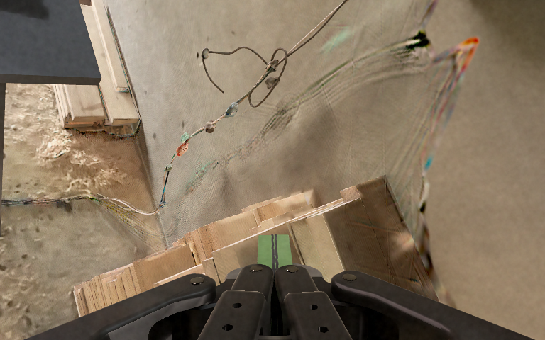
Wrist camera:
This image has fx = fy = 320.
- Is the wooden plank near (x=410, y=278) positioned to the left or right of the gripper in this frame?
- right
- Before grasping, in my camera's picture, do I need to go up or down to point straight at the wooden plank near (x=410, y=278)?
- down
- Compute the displacement from the fingertips to pixel (x=519, y=282) in the end-effector frame. Round it. Say it as you would aloud.
- right twelve inches, down five inches, forward nine inches
- Estimate how much forward motion is left before the fingertips come level with the wooden plank near (x=410, y=278). Round it. Say it as you would aloud.
- eleven inches
- Which way is pixel (x=370, y=167) from the hand, and how far along each of the hand's axes? Round it. Say it as you would aloud.
- right six inches, up zero inches, forward fifteen inches
- Is the gripper going to be short of pixel (x=538, y=78) even after moving 21 inches in the direction it points? Reply YES or NO.
- NO
